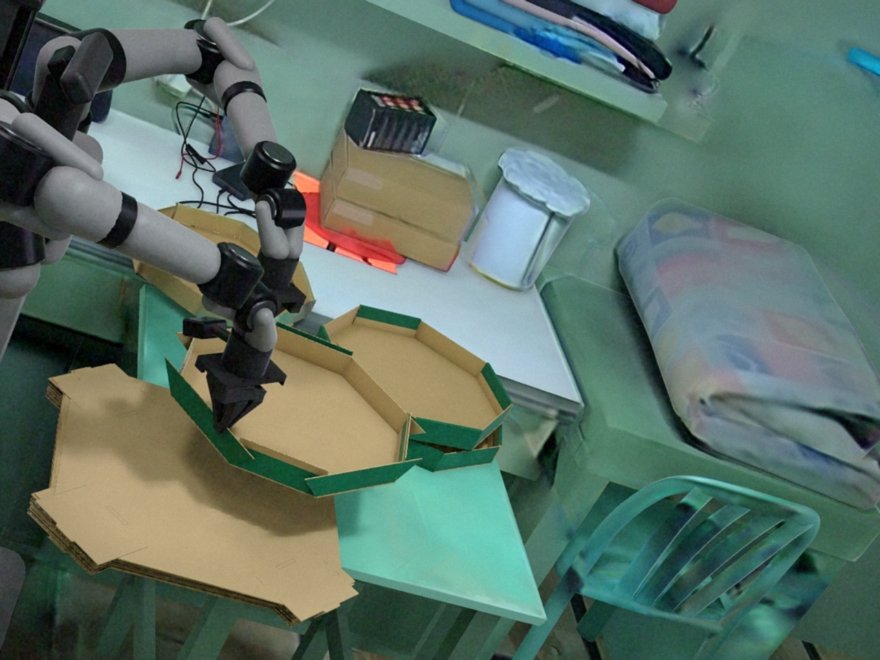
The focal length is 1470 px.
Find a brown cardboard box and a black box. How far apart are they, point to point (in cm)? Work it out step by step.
Brown cardboard box: pixel (388, 227), depth ≈ 286.1 cm
Black box: pixel (367, 120), depth ≈ 283.9 cm
Difference in the image plane ≈ 21.0 cm
Depth difference = 286.1 − 283.9 = 2.2 cm
Total distance = √(difference in the image plane² + depth difference²) = √(21.0² + 2.2²) = 21.1 cm
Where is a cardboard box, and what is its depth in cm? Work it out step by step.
Pixel: (373, 190)
Opposite edges: (329, 157), (476, 216)
Apparent span = √((476 − 329)² + (216 − 157)²) = 158 px
Actual span ≈ 32.1 cm
Depth = focal length × actual span ÷ apparent span = 1470 × 32.1 ÷ 158 = 298.7 cm
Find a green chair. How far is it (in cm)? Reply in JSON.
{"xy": [640, 540], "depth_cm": 303.2}
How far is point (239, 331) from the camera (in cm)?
180.4
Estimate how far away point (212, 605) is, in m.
2.077
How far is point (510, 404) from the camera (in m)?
2.436
